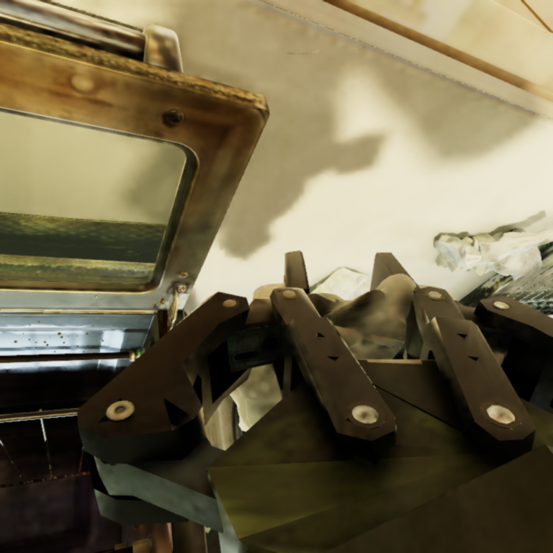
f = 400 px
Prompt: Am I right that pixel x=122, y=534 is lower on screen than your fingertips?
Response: Yes.

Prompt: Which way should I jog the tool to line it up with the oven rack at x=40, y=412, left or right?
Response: Left.

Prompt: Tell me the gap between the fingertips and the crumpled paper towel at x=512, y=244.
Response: 35.7 centimetres.

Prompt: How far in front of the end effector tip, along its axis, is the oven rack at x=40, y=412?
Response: 3.0 centimetres.

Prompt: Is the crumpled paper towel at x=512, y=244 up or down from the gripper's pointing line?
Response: Down.

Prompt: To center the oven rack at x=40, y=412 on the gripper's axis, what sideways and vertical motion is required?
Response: Left 16.3 centimetres; down 10.2 centimetres.

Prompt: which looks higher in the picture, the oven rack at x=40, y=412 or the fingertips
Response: The fingertips.

